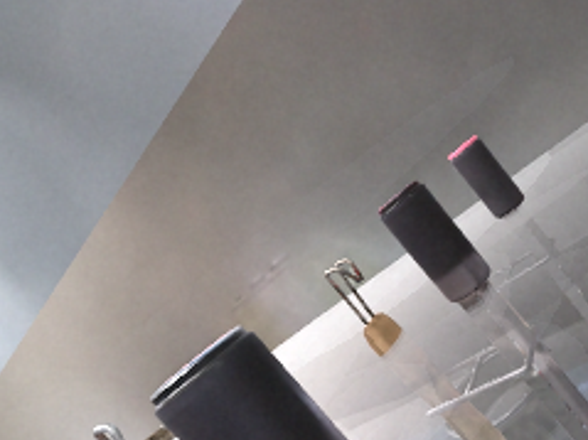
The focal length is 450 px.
> which of the spot at <572, 23> and the black cylinder located at <444, 242> does the camera see from farther away
Answer in a sentence.
As for the spot at <572, 23> and the black cylinder located at <444, 242>, the farther away is the spot at <572, 23>.
> Find which of the spot at <284, 158> and the spot at <360, 18> lies farther from the camera. Answer in a sentence.
Comparing the spot at <360, 18> and the spot at <284, 158>, the more distant object is the spot at <284, 158>.
> Would the spot at <483, 170> be farther from the viewpoint than the spot at <303, 6>?
no
> From the camera, how far is the spot at <266, 215> (cm)? Answer in a sentence.
Seen from the camera, the spot at <266, 215> lies at a depth of 83.2 centimetres.
> Guess how far the spot at <225, 183> is from the lens. Give it in cm. Answer in a sentence.
The camera sees the spot at <225, 183> at a depth of 85.8 centimetres.
> How far is the spot at <303, 6> from the black cylinder located at <444, 242> (cm)? Answer in a sentence.
The actual distance between the spot at <303, 6> and the black cylinder located at <444, 242> is close to 51.6 centimetres.
